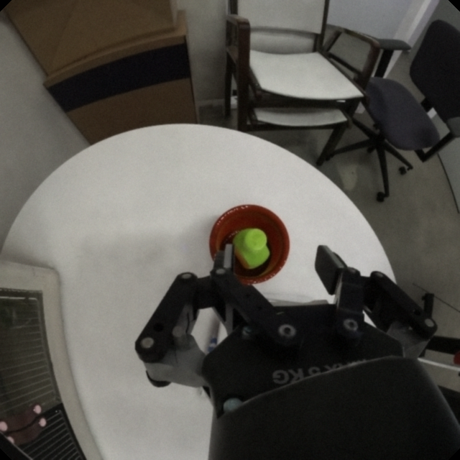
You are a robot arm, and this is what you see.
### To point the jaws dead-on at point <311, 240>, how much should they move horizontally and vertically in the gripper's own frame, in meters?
right: 0.090 meters, down: 0.052 meters

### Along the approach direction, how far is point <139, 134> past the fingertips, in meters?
0.266 meters

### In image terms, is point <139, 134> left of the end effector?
yes

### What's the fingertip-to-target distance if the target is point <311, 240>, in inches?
7.1 inches

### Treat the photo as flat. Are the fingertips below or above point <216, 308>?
above

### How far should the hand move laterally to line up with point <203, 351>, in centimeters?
left: 7.4 centimeters

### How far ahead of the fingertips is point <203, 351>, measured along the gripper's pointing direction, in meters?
0.050 meters

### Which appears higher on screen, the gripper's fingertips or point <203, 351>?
the gripper's fingertips

